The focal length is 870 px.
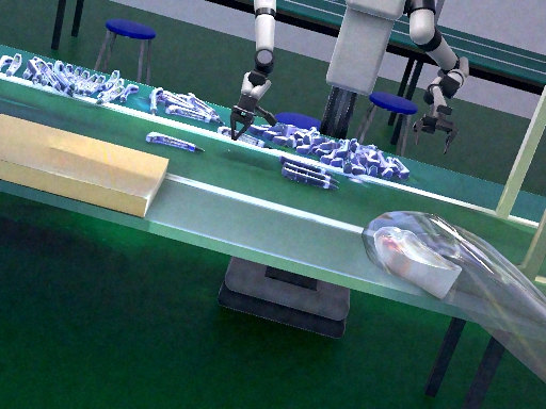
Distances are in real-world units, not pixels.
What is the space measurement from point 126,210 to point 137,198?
4.3 cm

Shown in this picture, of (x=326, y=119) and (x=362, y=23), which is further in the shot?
(x=326, y=119)

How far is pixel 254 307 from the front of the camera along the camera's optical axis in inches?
126.04

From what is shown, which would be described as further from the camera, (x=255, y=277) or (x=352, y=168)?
(x=255, y=277)

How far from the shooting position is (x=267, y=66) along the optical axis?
2.657 m

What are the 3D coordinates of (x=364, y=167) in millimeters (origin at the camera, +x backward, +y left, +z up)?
(-2854, -301, 121)

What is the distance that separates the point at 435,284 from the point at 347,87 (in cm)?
108.1

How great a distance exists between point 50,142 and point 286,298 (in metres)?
1.213

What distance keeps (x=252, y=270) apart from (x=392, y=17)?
1.044 m

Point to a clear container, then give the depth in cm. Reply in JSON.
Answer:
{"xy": [434, 264], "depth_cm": 215.7}

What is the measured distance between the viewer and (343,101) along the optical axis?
3175 millimetres

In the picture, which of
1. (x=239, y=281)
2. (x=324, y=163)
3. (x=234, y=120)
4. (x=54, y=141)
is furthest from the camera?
(x=239, y=281)

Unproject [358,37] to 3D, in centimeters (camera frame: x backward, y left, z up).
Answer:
(-296.8, -29.4, 57.2)

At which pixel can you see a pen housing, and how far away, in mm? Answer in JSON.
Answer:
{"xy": [256, 143], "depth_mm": 2689}

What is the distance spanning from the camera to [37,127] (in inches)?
92.75

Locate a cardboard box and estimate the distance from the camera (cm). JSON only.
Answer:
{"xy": [64, 164], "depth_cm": 217.7}

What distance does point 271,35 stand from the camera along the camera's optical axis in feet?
8.842

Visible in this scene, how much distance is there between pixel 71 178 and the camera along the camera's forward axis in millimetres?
2113

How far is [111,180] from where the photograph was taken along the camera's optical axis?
2163mm

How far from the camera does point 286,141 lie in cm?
290.9
